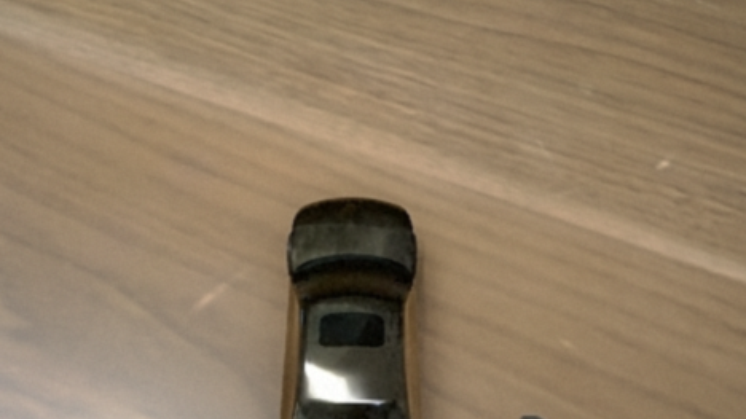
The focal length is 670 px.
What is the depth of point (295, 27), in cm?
20.2
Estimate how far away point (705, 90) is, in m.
0.193
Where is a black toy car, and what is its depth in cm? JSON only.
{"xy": [341, 359], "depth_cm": 12.6}
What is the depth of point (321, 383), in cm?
12.4
